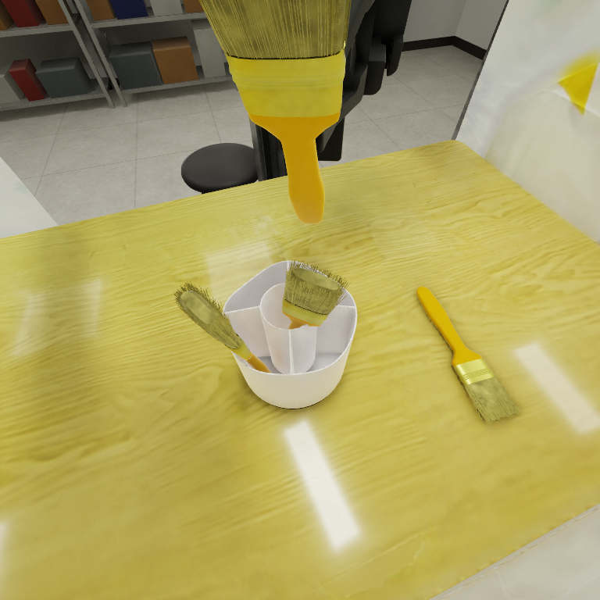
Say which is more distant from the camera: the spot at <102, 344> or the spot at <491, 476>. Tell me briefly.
I'd go with the spot at <102, 344>.
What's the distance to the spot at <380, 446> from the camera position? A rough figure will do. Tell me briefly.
Looks like 0.29 m.
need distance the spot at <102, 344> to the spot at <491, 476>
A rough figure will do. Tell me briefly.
0.46 m or so.
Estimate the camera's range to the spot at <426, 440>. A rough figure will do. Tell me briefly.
Its depth is about 0.29 m.
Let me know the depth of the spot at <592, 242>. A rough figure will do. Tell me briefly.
The spot at <592, 242> sits about 0.45 m away.
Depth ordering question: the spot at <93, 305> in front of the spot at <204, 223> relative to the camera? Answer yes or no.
Yes.
